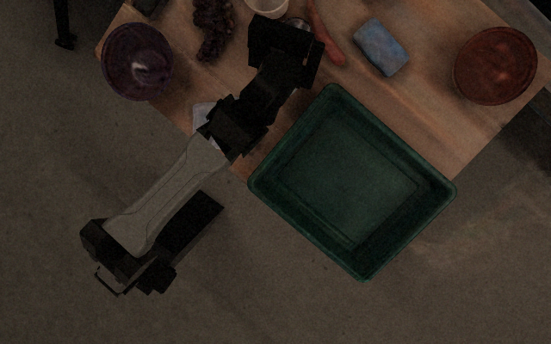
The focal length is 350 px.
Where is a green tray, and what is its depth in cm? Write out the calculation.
Location: (355, 153)
Edges: (287, 131), (414, 238)
Size in pixels = sqrt((414 - 287)^2 + (238 - 131)^2) = 166 px
Real size: about 33.4 cm
Depth = focal length * real size / size in pixels = 350 * 33.4 / 166 = 70.4 cm
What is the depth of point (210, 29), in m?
0.719
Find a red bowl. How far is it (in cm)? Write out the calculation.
Location: (475, 73)
Edges: (468, 39), (522, 93)
Size in pixels = sqrt((522 - 468)^2 + (93 - 39)^2) = 76 px
Real size: about 14.0 cm
Depth = focal length * real size / size in pixels = 350 * 14.0 / 76 = 64.5 cm
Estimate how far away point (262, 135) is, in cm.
51.2
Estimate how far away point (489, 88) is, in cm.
68.9
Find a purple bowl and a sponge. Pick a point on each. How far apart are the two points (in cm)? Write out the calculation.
Purple bowl: at (127, 53), depth: about 76.8 cm
Sponge: at (384, 43), depth: about 68.0 cm
Gap across the image: about 54.3 cm
Depth gap = 76.8 - 68.0 = 8.8 cm
Straight-line distance = sqrt(gap across the image^2 + depth gap^2) = sqrt(54.3^2 + 8.8^2) = 55.0 cm
